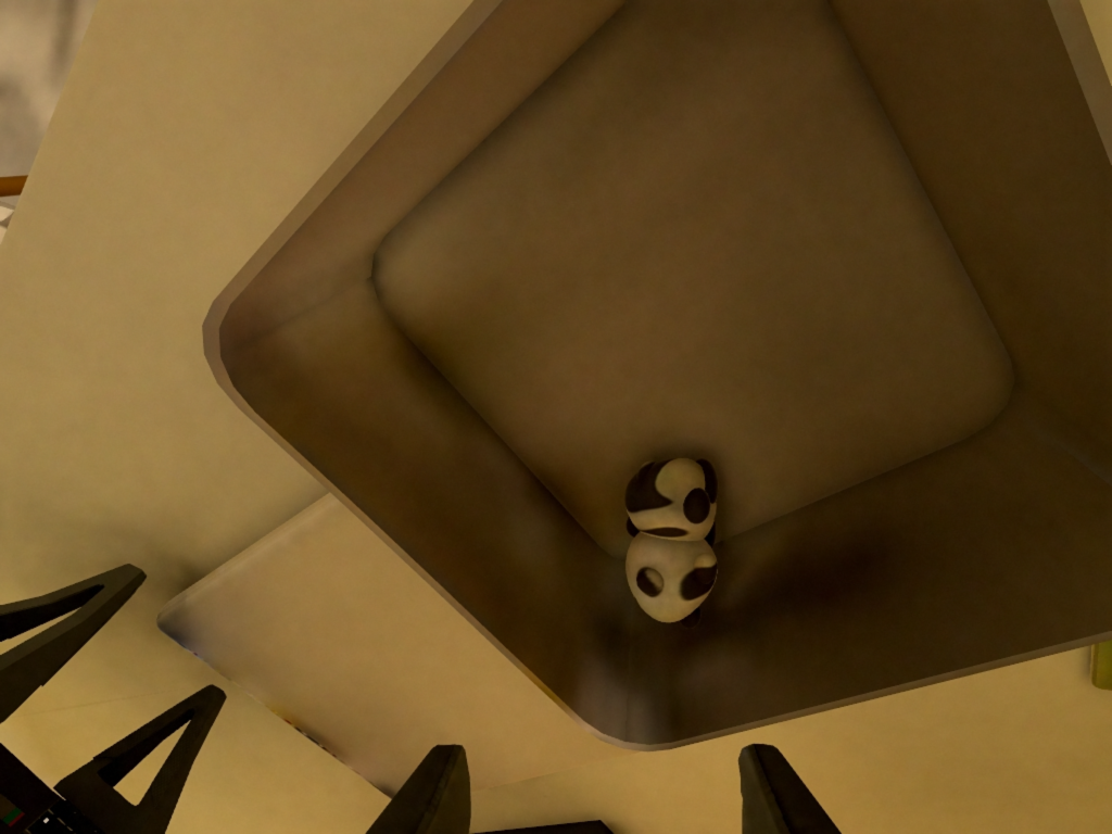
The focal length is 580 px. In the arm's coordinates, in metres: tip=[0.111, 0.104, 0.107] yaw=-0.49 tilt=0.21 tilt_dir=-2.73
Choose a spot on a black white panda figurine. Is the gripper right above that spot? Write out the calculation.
Black white panda figurine: at (664, 568)
Spot straight below the gripper: (644, 390)
Error right in the picture ≈ 0.009 m
Error up in the picture ≈ -0.049 m
Picture right, in the arm's axes = (cos(yaw), sin(yaw)) = (cos(-0.49), sin(-0.49)) = (0.882, -0.471)
Picture up, in the arm's axes = (-sin(yaw), cos(yaw)) = (0.471, 0.882)
Move = error right * picture right + error up * picture up = 0.009 * (0.882, -0.471) + (-0.049) * (0.471, 0.882) = (-0.015, -0.047) m
Target = tip + move = (0.111, 0.104) + (-0.015, -0.047) = (0.096, 0.057) m
Distance to move = sqrt((-0.015)^2 + (-0.047)^2) = 0.049 m
Lined up (within 0.02 m)? 0.049 >= 0.02, so no
